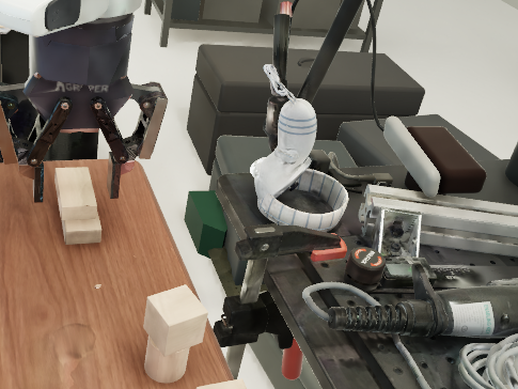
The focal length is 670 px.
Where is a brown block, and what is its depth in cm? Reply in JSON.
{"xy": [418, 145], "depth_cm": 69.6}
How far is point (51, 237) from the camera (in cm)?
56.1
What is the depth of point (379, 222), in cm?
63.8
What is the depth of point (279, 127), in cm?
66.4
